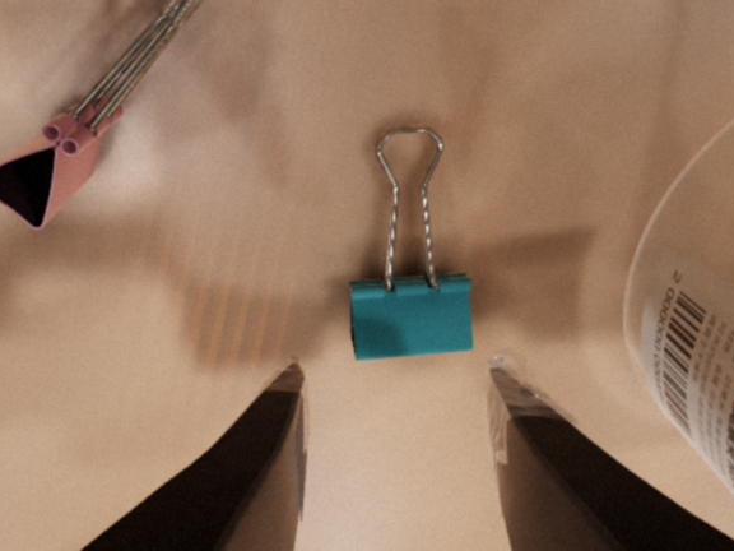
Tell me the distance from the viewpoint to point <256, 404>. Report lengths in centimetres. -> Approximately 9.2 cm
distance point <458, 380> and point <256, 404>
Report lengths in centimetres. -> Approximately 6.8 cm
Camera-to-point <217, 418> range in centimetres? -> Approximately 14.4 cm
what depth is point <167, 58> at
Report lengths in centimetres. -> Approximately 10.6 cm
